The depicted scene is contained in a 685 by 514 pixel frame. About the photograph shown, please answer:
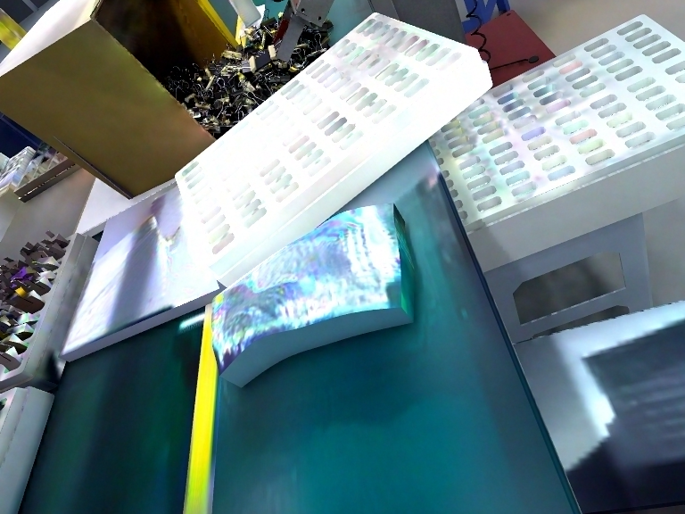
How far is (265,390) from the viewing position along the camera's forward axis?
533 millimetres

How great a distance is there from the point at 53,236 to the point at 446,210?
0.784 meters

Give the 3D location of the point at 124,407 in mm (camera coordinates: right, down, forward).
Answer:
(-315, 217, 639)

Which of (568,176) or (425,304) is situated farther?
(568,176)

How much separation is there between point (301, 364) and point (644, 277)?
786mm

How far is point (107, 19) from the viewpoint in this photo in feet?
3.332

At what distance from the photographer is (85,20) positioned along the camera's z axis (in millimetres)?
669

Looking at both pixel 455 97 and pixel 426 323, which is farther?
pixel 455 97

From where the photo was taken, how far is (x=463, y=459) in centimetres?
39.1

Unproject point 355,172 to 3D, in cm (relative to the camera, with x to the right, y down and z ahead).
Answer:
(1.8, -12.0, 62.7)

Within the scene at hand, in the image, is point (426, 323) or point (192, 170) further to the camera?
point (192, 170)

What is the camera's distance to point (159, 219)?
0.849 meters

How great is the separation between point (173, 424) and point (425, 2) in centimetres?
108.5

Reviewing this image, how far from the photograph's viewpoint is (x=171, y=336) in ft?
2.221

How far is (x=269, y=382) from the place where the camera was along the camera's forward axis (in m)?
0.537

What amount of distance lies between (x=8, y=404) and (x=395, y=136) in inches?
27.64

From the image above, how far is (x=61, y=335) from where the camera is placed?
2.543 feet
